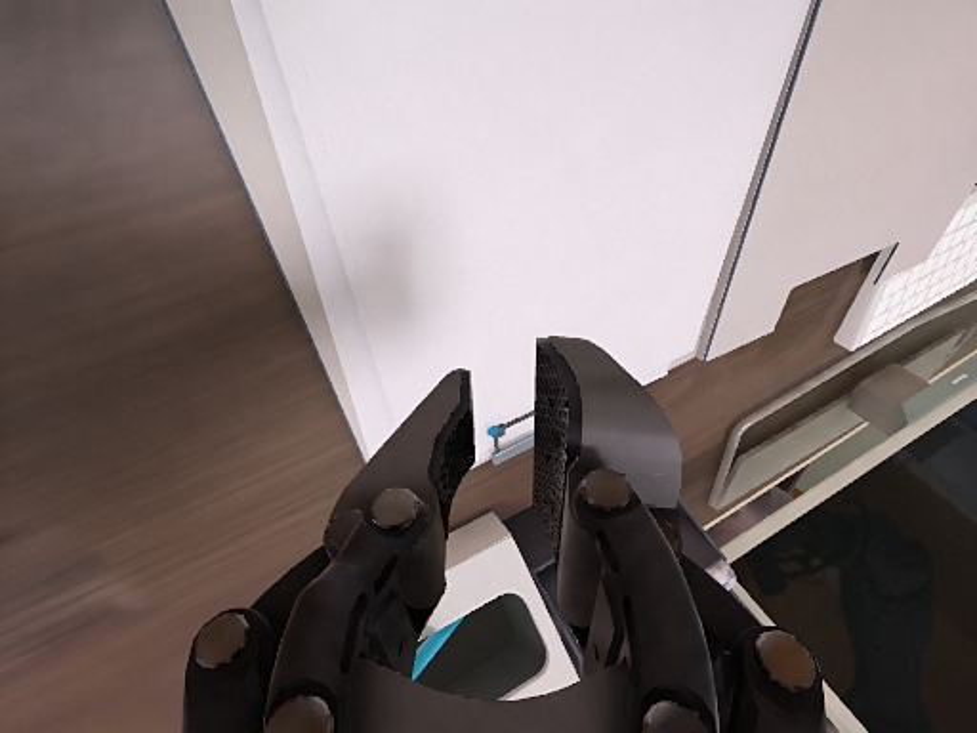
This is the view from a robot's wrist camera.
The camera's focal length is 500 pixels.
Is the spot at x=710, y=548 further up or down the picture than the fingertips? down
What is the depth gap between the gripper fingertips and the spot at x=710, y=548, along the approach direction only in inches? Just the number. 3.2
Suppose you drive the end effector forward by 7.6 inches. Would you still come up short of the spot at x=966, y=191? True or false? true
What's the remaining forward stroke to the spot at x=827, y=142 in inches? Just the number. 7.2
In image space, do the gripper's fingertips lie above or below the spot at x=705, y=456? above
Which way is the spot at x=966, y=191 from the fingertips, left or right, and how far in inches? right: 13.4
